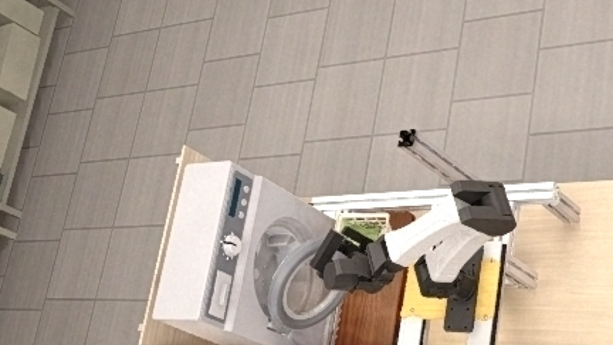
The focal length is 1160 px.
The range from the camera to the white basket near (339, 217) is 9.3 feet.
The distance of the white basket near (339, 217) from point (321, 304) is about 0.8 feet.
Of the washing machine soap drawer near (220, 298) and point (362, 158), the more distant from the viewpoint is point (362, 158).
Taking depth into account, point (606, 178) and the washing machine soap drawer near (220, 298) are 4.9 feet apart.
